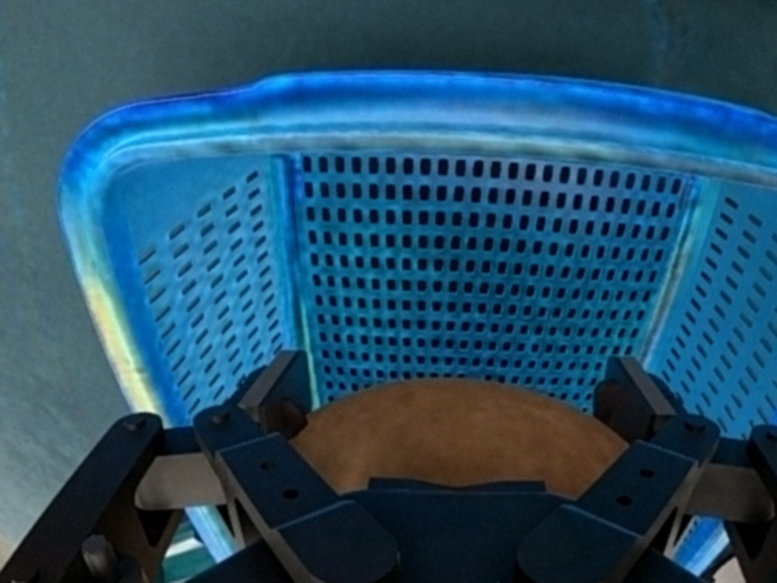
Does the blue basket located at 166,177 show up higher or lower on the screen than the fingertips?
higher
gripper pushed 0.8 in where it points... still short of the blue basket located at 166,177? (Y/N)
N
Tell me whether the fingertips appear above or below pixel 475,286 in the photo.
below
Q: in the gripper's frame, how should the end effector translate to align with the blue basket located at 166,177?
4 in to the left and 2 in up
